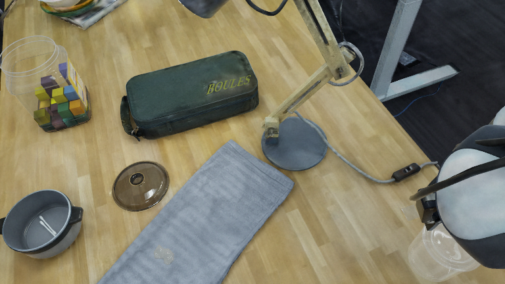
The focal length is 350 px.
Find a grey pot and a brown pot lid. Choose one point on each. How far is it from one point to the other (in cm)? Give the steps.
Grey pot: pixel (18, 229), depth: about 68.6 cm
Brown pot lid: pixel (146, 175), depth: about 74.5 cm
Difference across the image: about 25.6 cm
Depth difference = 74.5 - 68.6 = 5.9 cm
Straight-line distance = sqrt(difference across the image^2 + depth difference^2) = sqrt(25.6^2 + 5.9^2) = 26.3 cm
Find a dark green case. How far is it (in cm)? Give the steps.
Position in the image: (189, 103)
Opposite edges: (120, 114), (257, 78)
Apparent size = sqrt((257 - 120)^2 + (114 - 78)^2) = 142 px
Physical size: about 34.4 cm
Depth = focal length * physical size / apparent size = 350 * 34.4 / 142 = 84.8 cm
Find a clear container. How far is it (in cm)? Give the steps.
Position in the image: (56, 77)
Opposite edges: (18, 99), (74, 68)
Apparent size = sqrt((74 - 18)^2 + (99 - 68)^2) = 64 px
Physical size: about 14.2 cm
Depth = focal length * physical size / apparent size = 350 * 14.2 / 64 = 77.7 cm
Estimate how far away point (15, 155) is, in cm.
81.8
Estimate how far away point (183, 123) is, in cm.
81.0
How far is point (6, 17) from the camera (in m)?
1.15
